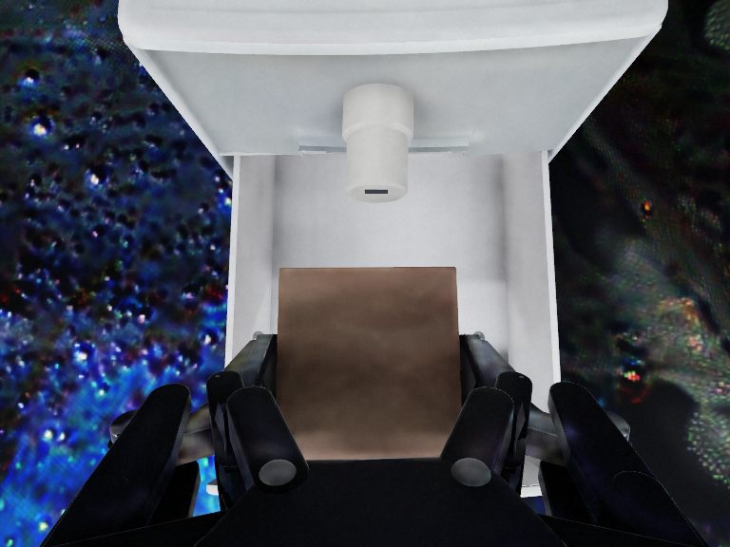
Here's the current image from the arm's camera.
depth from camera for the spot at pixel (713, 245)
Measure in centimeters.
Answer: Around 35.3 centimeters.
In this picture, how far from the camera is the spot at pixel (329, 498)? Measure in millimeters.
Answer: About 88 millimeters.
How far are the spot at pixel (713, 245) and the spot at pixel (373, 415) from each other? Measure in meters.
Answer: roughly 0.293 meters
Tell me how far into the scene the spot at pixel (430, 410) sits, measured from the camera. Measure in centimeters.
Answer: It's about 16.7 centimeters away.
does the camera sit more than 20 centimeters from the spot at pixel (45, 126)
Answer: yes
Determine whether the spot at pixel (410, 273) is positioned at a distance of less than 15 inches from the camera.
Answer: yes
